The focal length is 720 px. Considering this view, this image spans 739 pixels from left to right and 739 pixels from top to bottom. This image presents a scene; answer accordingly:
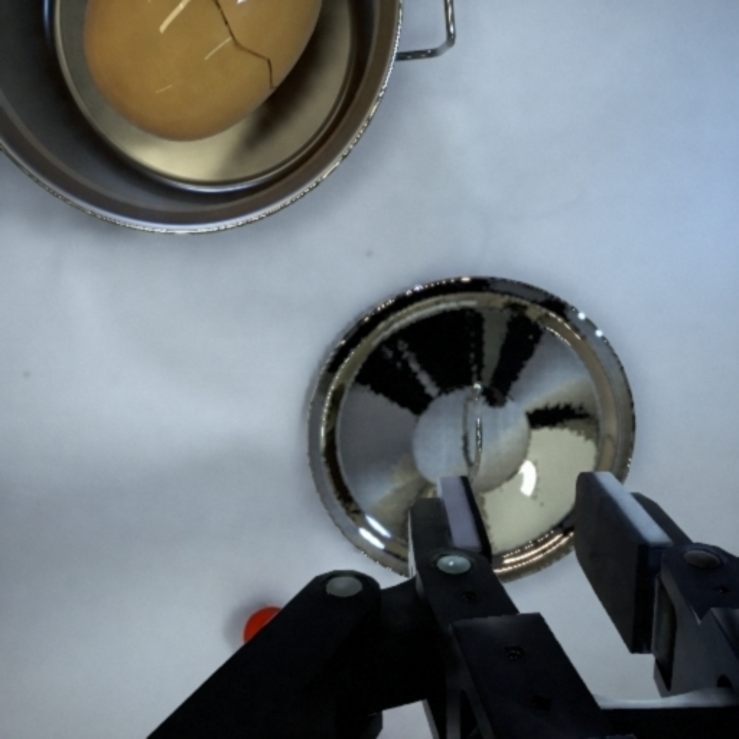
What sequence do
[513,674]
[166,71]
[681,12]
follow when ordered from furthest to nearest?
[681,12]
[166,71]
[513,674]

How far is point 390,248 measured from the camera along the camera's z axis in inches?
8.20

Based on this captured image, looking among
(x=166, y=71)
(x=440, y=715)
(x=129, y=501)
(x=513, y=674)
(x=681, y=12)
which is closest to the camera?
(x=513, y=674)

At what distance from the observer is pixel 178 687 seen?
0.801 ft

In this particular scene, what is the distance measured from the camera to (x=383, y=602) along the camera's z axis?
117mm

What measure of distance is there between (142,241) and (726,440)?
0.186 metres

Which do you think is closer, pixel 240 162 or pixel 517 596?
pixel 240 162

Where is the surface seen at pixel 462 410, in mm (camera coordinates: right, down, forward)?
(28, 12, 216)

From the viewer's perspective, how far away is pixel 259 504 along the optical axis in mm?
228

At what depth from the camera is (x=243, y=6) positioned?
0.152 metres

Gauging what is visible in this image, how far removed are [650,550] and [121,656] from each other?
186mm

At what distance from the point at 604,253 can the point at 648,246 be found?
0.013m

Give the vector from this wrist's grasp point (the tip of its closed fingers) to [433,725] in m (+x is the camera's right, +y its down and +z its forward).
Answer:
(-0.024, 0.022, -0.053)

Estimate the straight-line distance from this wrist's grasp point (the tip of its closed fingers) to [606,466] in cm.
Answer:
7.0

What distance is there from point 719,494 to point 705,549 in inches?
4.73

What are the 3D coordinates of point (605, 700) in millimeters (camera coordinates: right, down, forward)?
(29, 41, 89)

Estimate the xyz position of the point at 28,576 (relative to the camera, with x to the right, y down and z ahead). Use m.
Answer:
(-0.110, 0.067, 0.234)

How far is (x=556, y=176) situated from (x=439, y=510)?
106 millimetres

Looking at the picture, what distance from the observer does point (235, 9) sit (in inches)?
5.97

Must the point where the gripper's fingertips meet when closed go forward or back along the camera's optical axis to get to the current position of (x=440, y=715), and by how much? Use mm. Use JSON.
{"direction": "back", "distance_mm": 52}

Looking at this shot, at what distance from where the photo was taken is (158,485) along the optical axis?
226 millimetres

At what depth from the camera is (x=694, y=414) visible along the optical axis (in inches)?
8.71

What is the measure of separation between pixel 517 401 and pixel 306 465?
6.7cm

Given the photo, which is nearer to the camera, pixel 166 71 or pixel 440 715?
pixel 440 715

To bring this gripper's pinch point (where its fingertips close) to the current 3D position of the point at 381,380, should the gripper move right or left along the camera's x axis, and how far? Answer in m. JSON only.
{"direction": "left", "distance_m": 0.030}

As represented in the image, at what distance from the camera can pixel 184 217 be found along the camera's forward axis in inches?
6.66
